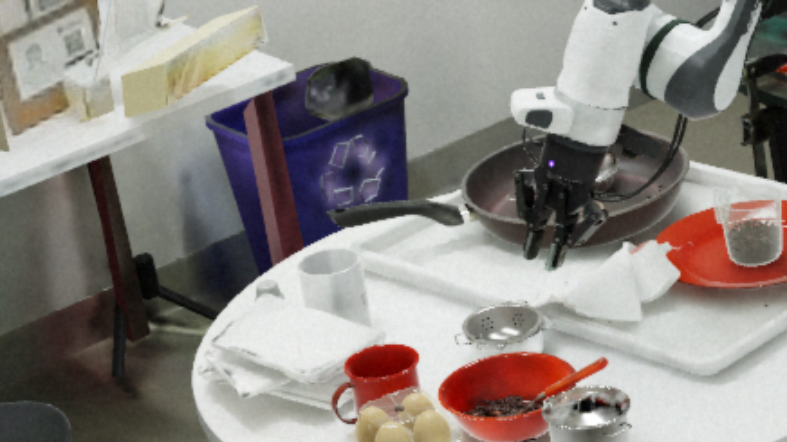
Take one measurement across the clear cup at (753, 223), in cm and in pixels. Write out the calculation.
Physical span ≈ 7.5 cm
Opposite edges: (722, 223), (781, 223)
Span in the image = 781 - 722 = 59 px
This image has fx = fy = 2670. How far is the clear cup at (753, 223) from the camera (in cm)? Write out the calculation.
Distance = focal length * physical span / span in the image = 2670 * 7.5 / 59 = 339.4 cm
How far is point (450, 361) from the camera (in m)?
3.296
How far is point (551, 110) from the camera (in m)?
3.123
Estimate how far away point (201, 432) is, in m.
4.775
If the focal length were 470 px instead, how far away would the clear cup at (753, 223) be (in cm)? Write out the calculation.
Distance = focal length * physical span / span in the image = 470 * 7.5 / 59 = 59.7 cm
